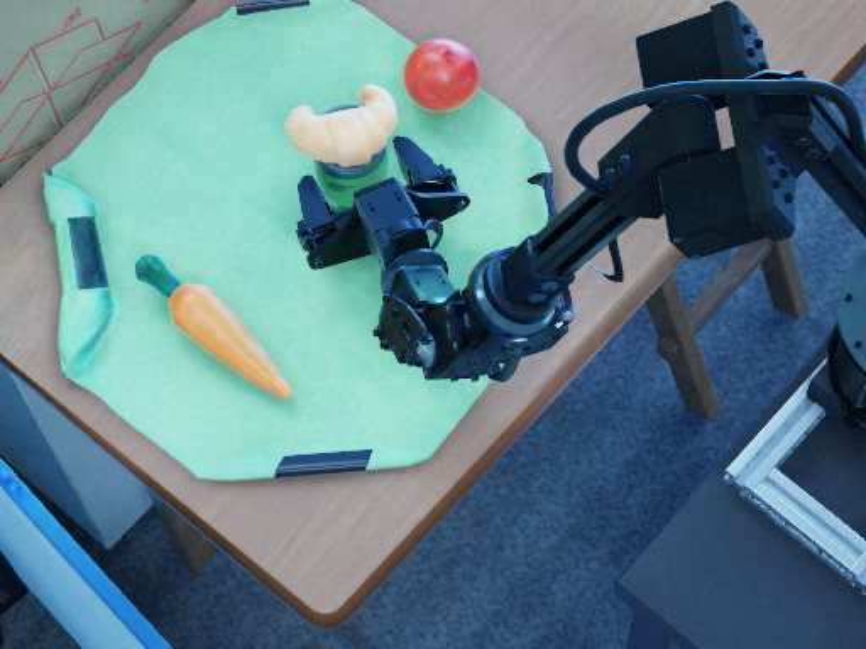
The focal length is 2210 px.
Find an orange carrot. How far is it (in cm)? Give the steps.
Position in the image: (191, 306)
Opposite edges: (142, 255), (287, 400)
Size in the image = √((287 - 142)² + (400 - 255)²) = 205 px
True size ≈ 12.1 cm
Distance from the camera = focal length × true size / size in the image = 2210 × 12.1 / 205 = 130.4 cm
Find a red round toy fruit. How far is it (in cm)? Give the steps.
Position in the image: (435, 63)
Opposite edges: (402, 75), (479, 75)
Size in the image = 479 - 402 = 77 px
True size ≈ 4.7 cm
Distance from the camera = focal length × true size / size in the image = 2210 × 4.7 / 77 = 134.9 cm
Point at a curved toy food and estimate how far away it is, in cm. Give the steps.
Position in the image: (352, 141)
Opposite edges: (294, 147), (395, 114)
Size in the image = √((395 - 294)² + (147 - 114)²) = 106 px
True size ≈ 6.1 cm
Distance from the camera = focal length × true size / size in the image = 2210 × 6.1 / 106 = 127.2 cm
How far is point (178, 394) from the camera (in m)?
1.29
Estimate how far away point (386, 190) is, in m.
1.24
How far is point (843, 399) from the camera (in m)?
1.26
